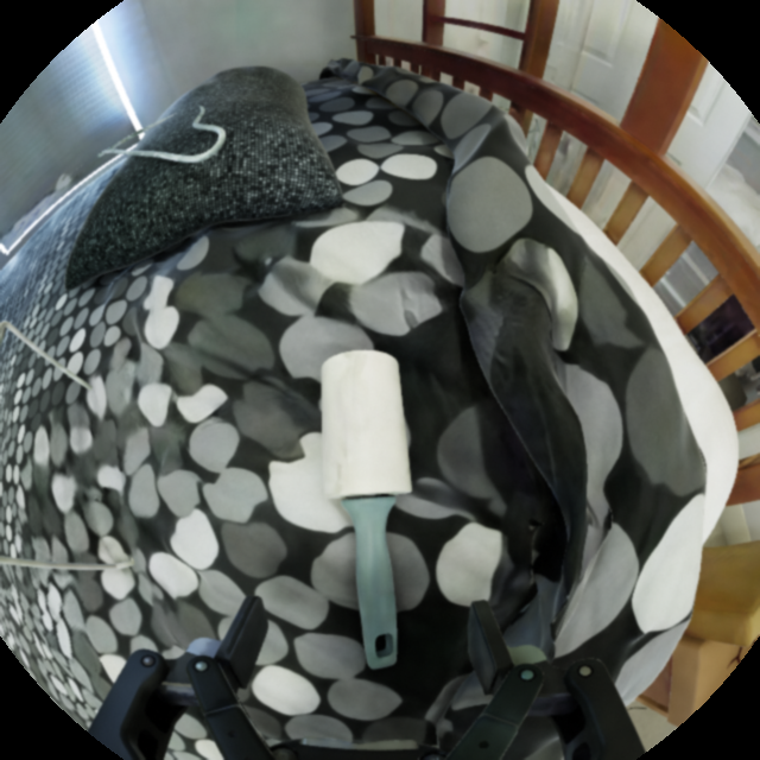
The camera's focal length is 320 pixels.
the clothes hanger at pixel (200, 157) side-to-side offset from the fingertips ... 17.5 centimeters left
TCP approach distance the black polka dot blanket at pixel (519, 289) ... 11.2 centimeters
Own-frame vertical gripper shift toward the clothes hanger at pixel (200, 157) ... up
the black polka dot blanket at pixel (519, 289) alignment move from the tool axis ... 11.1 centimeters right / 15.8 centimeters up
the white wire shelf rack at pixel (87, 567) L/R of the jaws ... left
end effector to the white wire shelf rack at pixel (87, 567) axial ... 3.7 centimeters
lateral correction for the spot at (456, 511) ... right
